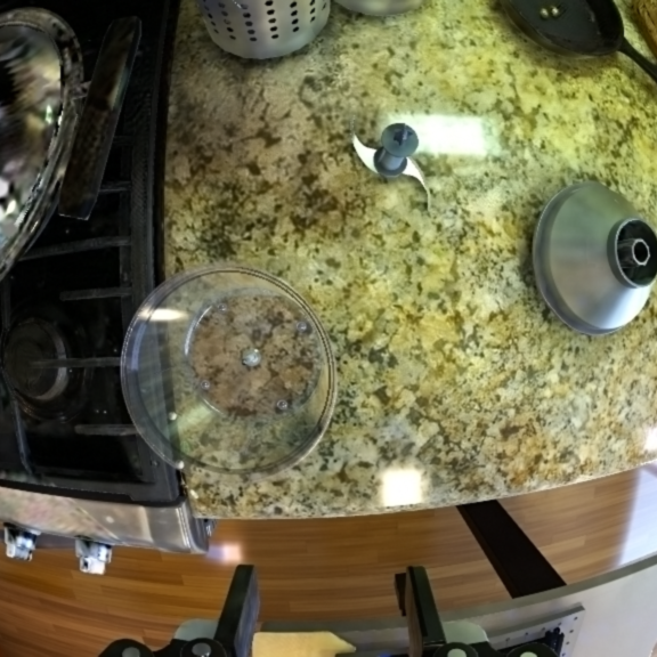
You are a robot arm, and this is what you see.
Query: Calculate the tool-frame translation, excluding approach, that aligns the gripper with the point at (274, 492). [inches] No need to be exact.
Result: Move 2in to the left and 3in down.
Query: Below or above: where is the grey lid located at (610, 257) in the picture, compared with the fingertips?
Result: In the picture, the grey lid located at (610, 257) is above the fingertips.
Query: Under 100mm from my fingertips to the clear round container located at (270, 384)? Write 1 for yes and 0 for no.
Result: 0
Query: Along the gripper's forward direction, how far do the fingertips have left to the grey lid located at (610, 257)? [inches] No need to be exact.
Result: Approx. 6in.
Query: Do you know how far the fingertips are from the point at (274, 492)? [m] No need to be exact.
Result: roughly 0.23m
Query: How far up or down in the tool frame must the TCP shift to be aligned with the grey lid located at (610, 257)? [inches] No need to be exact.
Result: The gripper should go 5in up.
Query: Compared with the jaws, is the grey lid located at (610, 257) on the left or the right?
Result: Right for the grey lid located at (610, 257).
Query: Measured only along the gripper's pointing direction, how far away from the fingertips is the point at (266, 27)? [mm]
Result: I'd say 184mm.
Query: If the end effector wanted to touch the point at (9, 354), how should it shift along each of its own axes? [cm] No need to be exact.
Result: You'd move 33cm to the left, 4cm up and 21cm forward.
